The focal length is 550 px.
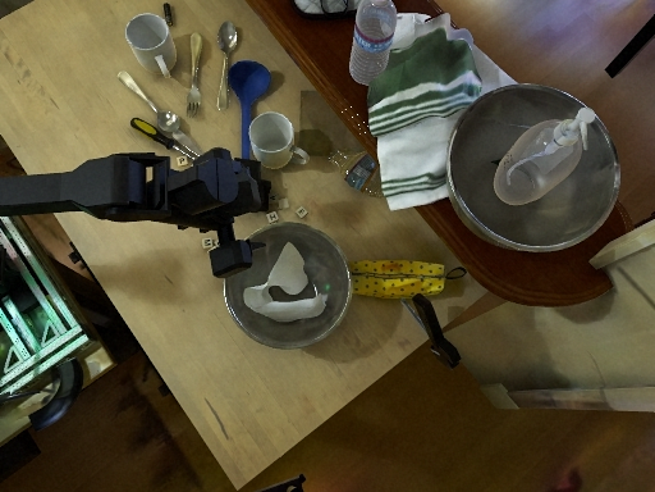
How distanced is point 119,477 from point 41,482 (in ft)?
0.810

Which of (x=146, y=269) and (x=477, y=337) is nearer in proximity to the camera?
(x=146, y=269)

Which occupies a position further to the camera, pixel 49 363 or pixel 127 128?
pixel 127 128

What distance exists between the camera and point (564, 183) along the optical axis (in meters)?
0.907

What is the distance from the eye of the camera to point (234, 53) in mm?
1171

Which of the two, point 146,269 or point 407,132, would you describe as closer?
point 407,132

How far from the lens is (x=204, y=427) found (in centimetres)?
97.0

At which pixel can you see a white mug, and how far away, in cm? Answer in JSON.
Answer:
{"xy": [274, 155], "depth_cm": 101.9}

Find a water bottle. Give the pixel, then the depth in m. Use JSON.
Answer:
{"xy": [379, 44], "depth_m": 0.862}

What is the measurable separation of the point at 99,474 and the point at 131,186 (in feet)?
4.893

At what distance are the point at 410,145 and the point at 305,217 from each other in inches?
10.35

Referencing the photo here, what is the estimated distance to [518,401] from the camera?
167.3 cm

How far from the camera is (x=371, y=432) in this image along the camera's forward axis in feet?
6.106

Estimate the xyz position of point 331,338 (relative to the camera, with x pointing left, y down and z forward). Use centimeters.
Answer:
(-0.8, 17.2, 102.0)

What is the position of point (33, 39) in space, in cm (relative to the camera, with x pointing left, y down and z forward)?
(61.8, -43.5, 116.1)

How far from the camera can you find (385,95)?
3.051 ft

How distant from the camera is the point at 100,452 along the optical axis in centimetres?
180.8

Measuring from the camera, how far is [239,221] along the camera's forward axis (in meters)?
1.073

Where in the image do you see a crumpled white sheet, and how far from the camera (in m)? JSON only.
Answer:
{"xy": [296, 276], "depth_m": 0.998}

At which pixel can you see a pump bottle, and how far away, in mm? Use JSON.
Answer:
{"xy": [552, 155], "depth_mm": 741}

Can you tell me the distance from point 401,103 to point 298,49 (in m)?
0.237
